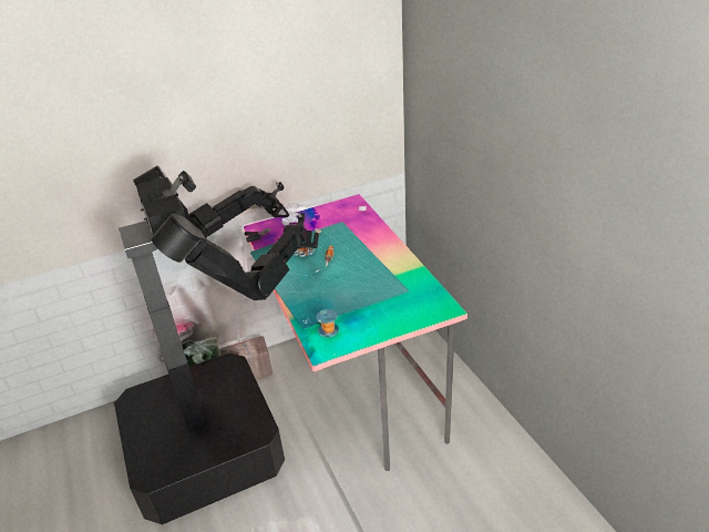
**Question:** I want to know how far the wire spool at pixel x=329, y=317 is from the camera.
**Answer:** roughly 2.12 m

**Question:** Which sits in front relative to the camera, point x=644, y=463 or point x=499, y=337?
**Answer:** point x=644, y=463

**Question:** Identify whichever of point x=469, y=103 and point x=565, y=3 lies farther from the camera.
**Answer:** point x=469, y=103

